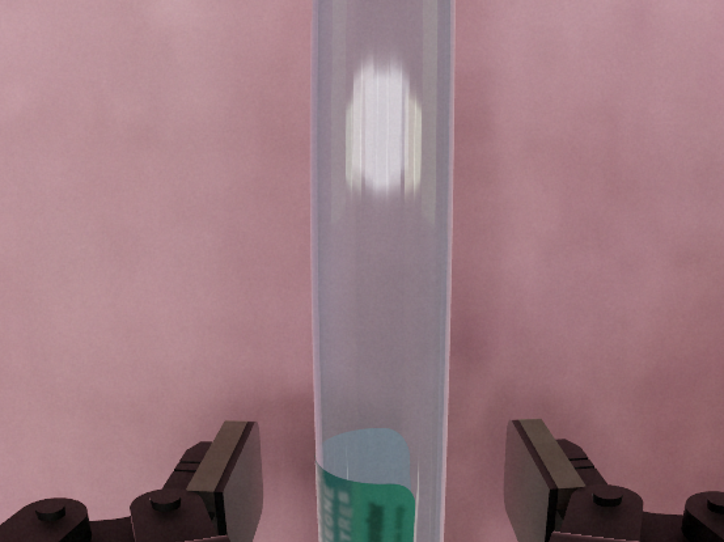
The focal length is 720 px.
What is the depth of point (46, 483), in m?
0.170
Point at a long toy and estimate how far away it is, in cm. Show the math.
Position in the image: (359, 75)
Edge pixels: (310, 134), (453, 135)
Span in the image = √((453 - 310)² + (135 - 134)²) = 143 px
Actual span ≈ 2.7 cm
Depth = focal length × actual span / span in the image = 720 × 2.7 / 143 = 13.6 cm
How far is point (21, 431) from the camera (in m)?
0.167
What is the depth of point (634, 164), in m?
0.163
